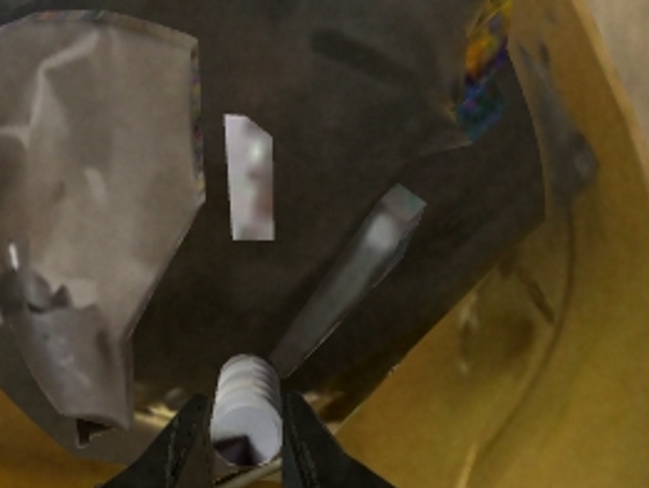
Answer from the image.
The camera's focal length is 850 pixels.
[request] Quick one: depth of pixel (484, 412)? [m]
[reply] 0.238 m
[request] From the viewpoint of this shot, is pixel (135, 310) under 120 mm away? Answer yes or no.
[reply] no
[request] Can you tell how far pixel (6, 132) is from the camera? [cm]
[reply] 16.3 cm
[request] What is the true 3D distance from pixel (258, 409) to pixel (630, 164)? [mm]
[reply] 81 mm
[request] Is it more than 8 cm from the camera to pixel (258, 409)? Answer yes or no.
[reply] yes
